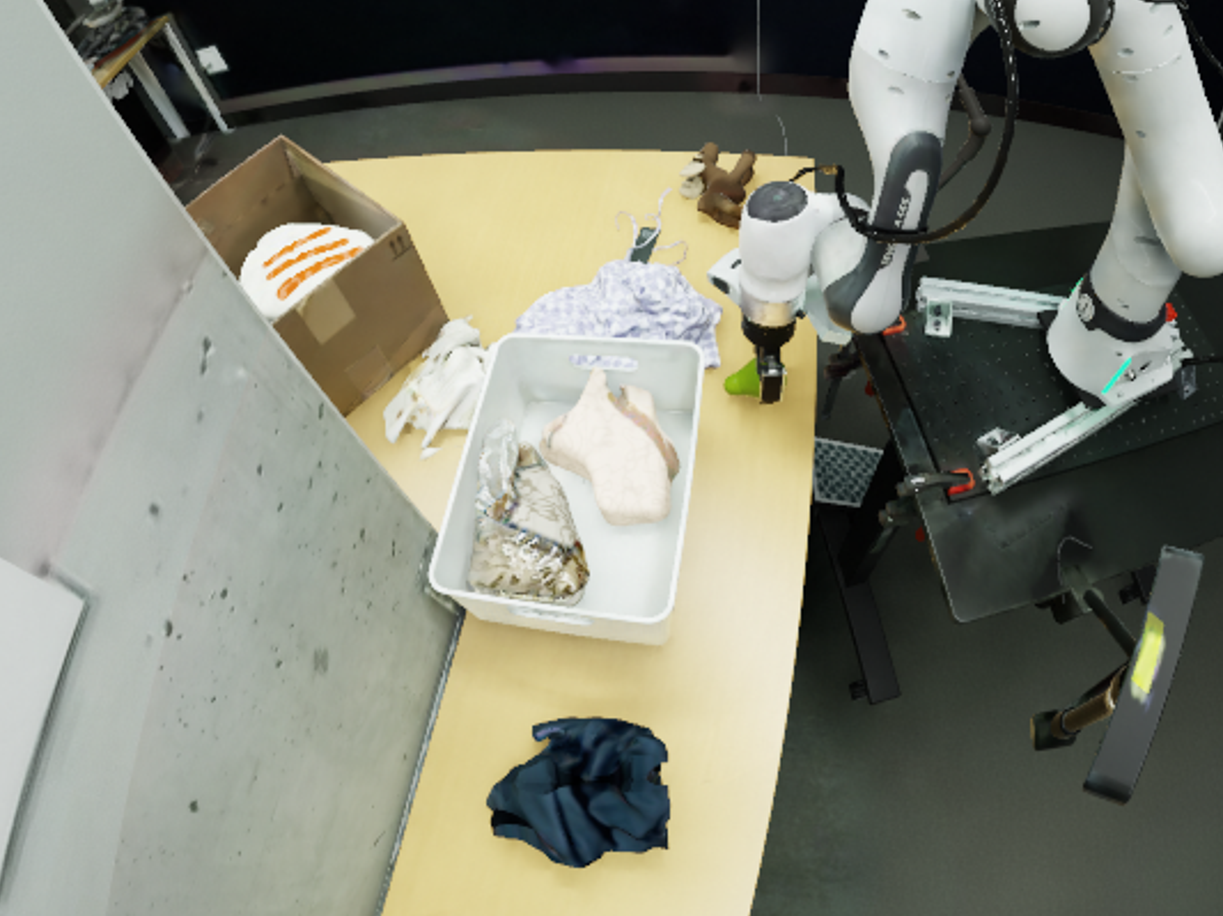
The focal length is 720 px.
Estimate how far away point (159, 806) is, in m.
0.436
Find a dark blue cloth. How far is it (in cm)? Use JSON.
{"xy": [620, 788], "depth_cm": 70.3}
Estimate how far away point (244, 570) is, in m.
0.536
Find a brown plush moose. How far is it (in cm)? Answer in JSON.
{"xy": [726, 205], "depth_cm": 119.7}
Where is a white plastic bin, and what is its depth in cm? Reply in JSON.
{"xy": [650, 568], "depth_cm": 95.4}
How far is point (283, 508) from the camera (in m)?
0.582
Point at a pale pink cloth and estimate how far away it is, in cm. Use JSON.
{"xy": [604, 448], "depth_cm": 99.1}
